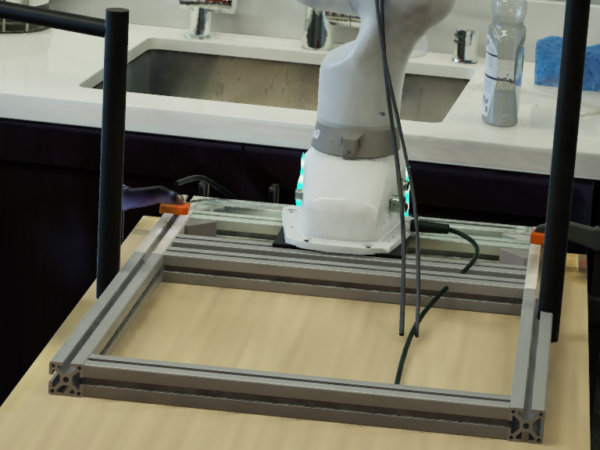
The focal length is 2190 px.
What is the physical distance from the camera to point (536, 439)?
2.30 m

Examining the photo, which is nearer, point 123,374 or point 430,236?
point 123,374

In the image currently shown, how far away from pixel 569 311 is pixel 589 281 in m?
0.44

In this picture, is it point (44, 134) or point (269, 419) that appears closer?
point (269, 419)

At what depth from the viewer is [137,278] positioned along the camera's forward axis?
2658mm

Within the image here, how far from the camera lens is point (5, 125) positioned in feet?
10.75

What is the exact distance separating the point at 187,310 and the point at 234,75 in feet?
3.57

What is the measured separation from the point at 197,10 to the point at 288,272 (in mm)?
1058

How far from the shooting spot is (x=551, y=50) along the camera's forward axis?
348.7cm

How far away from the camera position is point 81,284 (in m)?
3.33

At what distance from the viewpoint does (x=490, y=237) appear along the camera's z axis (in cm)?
292.9

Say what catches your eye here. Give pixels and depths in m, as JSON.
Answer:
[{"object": "small chrome faucet", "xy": [204, 22], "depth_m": 3.714}, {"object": "dish soap bottle", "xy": [511, 13], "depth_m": 3.171}]

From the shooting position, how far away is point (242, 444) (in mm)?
2250

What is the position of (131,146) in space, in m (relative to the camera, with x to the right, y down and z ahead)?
(-0.249, -0.116, 3.244)

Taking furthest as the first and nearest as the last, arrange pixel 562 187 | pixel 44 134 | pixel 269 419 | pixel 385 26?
pixel 44 134
pixel 385 26
pixel 562 187
pixel 269 419

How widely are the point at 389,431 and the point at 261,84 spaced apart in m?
1.47

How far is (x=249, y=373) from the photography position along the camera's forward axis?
2347 mm

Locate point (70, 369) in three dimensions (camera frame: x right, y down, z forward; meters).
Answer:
(-0.247, 0.156, 2.362)
